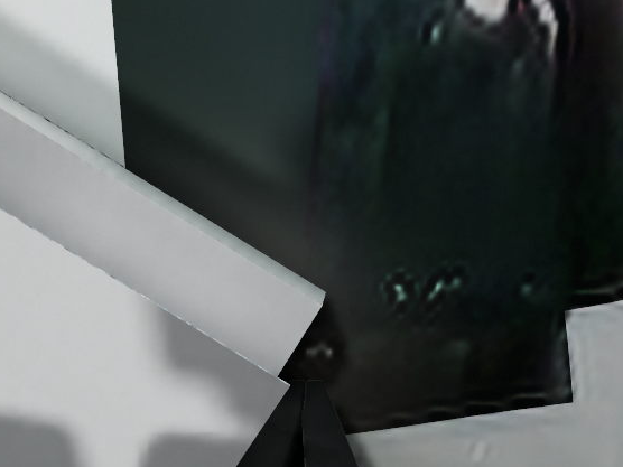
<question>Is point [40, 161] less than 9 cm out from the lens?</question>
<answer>no</answer>
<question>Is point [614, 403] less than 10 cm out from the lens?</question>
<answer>no</answer>
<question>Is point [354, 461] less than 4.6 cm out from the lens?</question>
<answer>no</answer>
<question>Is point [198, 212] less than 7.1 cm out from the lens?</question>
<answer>no</answer>
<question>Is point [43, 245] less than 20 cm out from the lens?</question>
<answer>yes</answer>
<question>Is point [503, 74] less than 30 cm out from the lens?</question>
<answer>yes</answer>
